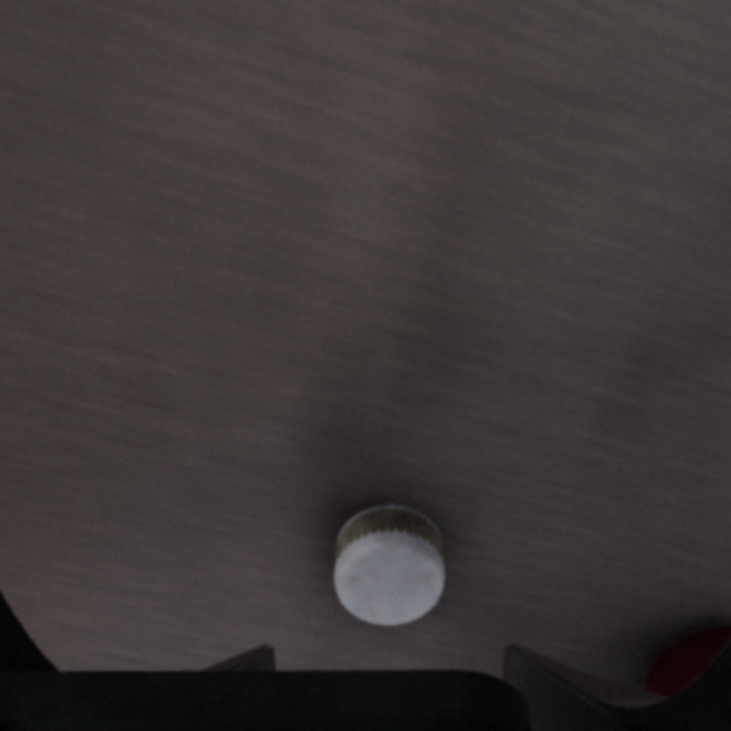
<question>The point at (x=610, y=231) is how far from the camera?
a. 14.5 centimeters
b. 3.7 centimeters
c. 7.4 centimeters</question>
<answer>a</answer>
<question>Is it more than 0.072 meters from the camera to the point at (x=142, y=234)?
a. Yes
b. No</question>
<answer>a</answer>
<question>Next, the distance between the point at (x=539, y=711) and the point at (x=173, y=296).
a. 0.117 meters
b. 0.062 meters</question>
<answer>a</answer>
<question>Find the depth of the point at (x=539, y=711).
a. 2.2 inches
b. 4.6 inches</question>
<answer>b</answer>
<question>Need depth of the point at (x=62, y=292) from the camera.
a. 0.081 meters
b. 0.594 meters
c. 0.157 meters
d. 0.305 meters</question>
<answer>c</answer>
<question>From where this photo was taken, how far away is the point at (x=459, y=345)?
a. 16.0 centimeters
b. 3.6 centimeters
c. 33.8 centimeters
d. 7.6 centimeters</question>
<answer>a</answer>
